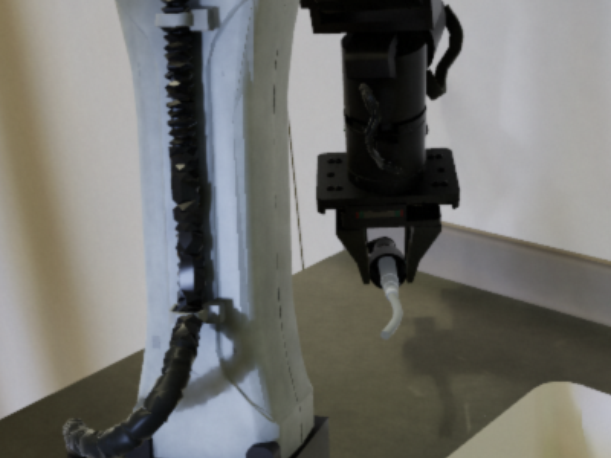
**Question:** How far does the surface at [240, 318] sit from the surface at [278, 86]?
**Answer:** roughly 0.089 m

**Question:** Work out how far the surface at [278, 86] is from the camera's viewpoint.
**Answer:** The camera is 0.335 m from the surface at [278, 86].

**Question:** What's the depth to the surface at [240, 318]?
**Answer:** Looks like 0.322 m.

**Question:** Give me the depth of the surface at [182, 86].
**Answer:** 0.301 m.

**Question:** what is distance of the surface at [203, 348] to the camera
**Answer:** Roughly 0.326 m.

**Question:** how far is it the surface at [182, 86] to the surface at [226, 435]
**Answer:** Around 0.130 m.

**Question:** How far into the scene is the surface at [226, 435], counting from the camera?
**Answer:** Estimated at 0.329 m.

